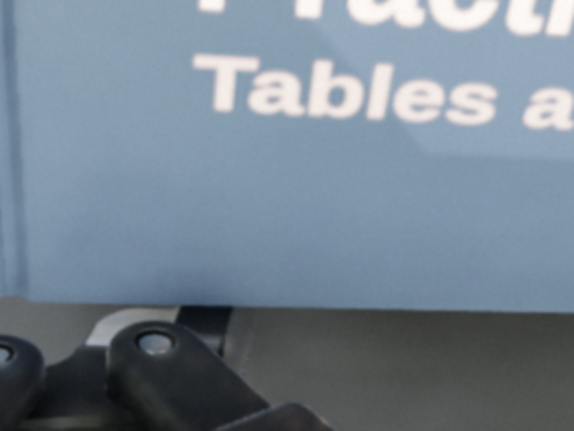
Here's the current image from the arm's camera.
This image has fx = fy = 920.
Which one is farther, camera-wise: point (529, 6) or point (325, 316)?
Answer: Point (325, 316).
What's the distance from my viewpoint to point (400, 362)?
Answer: 20 centimeters.
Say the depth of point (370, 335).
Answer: 19 centimeters.
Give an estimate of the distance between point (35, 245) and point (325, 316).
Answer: 8 centimeters.
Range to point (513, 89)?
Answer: 11 centimeters.
